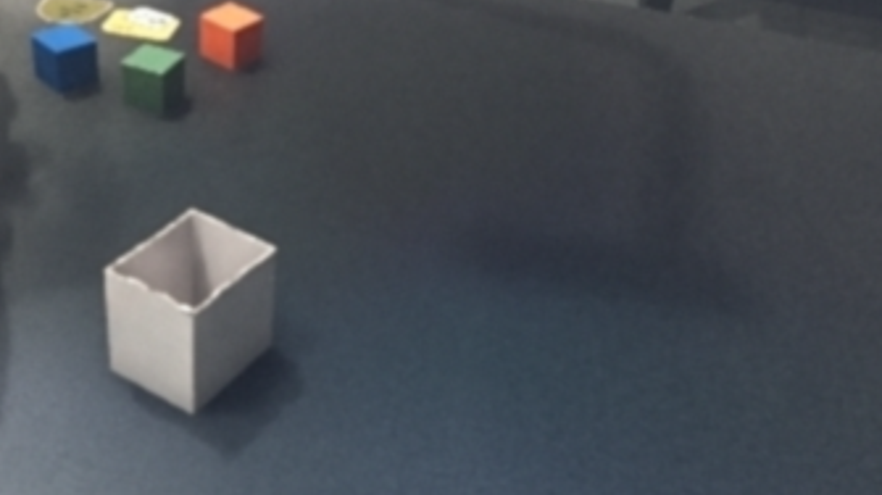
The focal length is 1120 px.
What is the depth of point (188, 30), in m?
0.788
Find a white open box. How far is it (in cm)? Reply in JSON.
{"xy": [169, 340], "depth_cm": 47.5}
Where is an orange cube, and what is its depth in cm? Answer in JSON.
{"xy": [235, 32], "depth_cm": 73.3}
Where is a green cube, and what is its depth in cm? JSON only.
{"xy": [156, 85], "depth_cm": 68.0}
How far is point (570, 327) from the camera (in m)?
0.566
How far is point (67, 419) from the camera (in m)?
0.481
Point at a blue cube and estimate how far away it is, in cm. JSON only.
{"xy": [53, 67], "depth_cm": 69.1}
